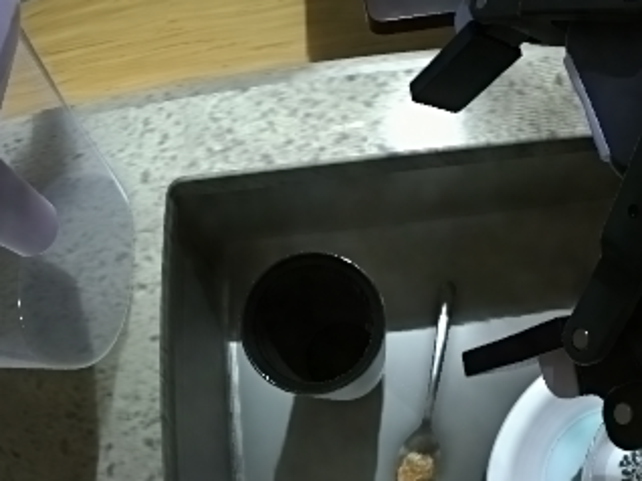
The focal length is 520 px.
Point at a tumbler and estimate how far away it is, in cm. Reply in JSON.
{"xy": [332, 328], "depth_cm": 44.0}
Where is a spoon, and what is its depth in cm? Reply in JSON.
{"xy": [424, 463], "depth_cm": 38.4}
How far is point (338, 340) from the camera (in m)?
0.435
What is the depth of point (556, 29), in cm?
12.9
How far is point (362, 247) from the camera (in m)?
0.483
